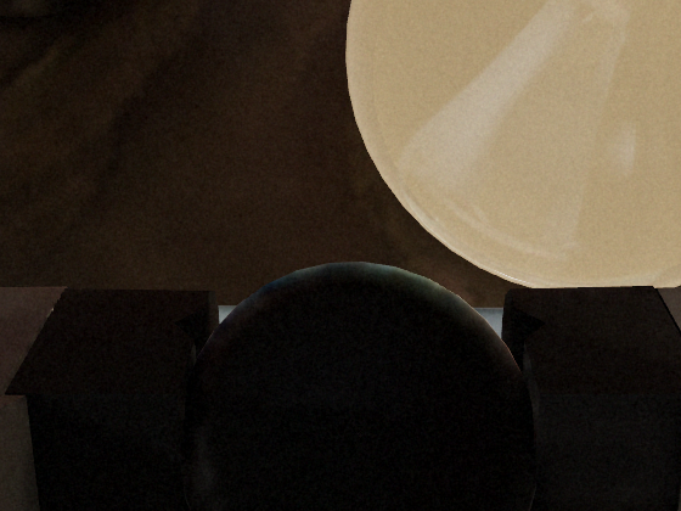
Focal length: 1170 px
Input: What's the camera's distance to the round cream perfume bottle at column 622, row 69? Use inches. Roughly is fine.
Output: 6 inches
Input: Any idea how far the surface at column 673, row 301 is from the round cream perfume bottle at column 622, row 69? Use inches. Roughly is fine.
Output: 3 inches
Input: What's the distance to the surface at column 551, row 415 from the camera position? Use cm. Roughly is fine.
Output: 6 centimetres
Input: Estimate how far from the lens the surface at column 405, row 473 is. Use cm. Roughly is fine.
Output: 6 centimetres
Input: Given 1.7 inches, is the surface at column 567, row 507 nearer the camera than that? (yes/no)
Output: no
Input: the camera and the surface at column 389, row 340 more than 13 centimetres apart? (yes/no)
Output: no
